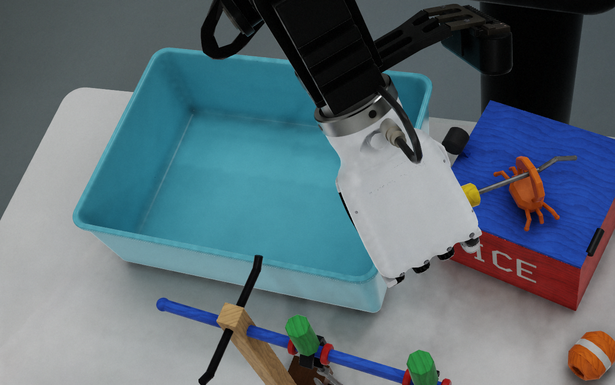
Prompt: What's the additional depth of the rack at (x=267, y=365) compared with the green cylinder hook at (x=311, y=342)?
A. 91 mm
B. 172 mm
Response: A

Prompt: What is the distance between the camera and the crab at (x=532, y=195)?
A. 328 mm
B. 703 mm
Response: B

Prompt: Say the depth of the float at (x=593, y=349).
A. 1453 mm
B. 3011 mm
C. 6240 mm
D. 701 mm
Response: D

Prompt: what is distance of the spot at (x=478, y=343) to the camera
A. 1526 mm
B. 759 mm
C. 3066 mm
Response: B

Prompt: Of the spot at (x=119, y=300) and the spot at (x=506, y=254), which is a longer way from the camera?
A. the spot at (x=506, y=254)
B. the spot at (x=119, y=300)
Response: B

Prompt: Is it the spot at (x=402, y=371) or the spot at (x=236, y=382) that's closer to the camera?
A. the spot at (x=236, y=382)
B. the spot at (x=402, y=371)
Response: B

